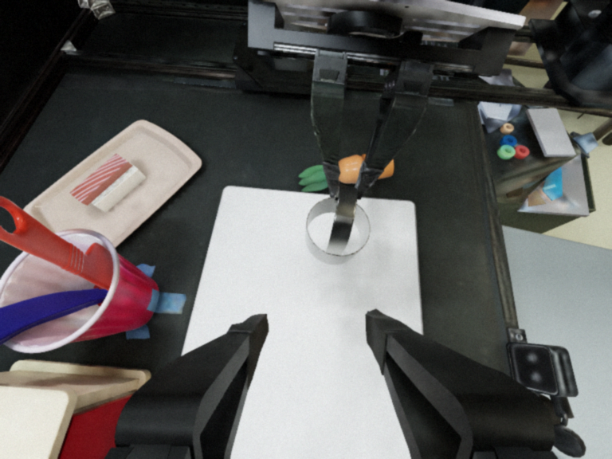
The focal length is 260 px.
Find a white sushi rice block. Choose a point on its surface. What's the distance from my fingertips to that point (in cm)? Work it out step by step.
Where the fingertips would meet: pixel (314, 316), depth ~ 14.5 cm
White sushi rice block: pixel (133, 174), depth ~ 36.1 cm
Forward = object depth - fingertip depth = 36.1 - 14.5 = 21.6 cm
Right of the fingertips ~ -24.7 cm
Down from the fingertips ~ -12.6 cm
Straight-line distance = sqrt(forward**2 + right**2 + down**2) = sqrt(21.6**2 + (-24.7)**2 + (-12.6)**2) = 35.1 cm
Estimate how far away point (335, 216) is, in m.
0.180
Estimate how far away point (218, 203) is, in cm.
37.3
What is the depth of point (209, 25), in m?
0.530
